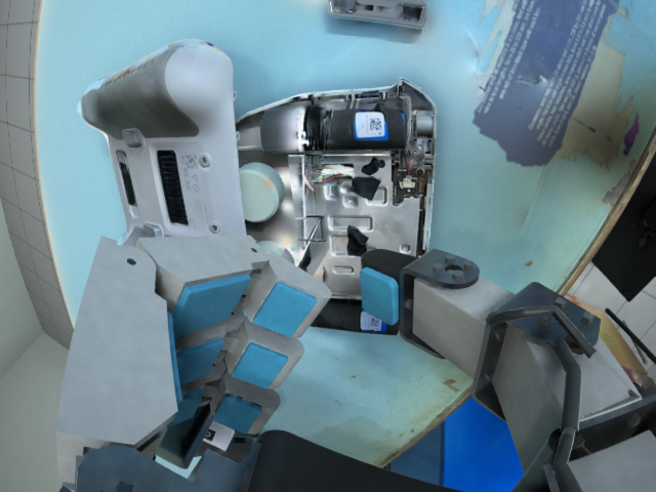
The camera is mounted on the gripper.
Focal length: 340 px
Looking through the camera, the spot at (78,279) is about 31.6 cm away.
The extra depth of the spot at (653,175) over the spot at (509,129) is 36.4 cm.
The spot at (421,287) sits 11.7 cm from the camera.
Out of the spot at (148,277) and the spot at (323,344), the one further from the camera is the spot at (323,344).
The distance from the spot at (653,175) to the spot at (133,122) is 94.3 cm.
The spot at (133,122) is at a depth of 16.8 cm.
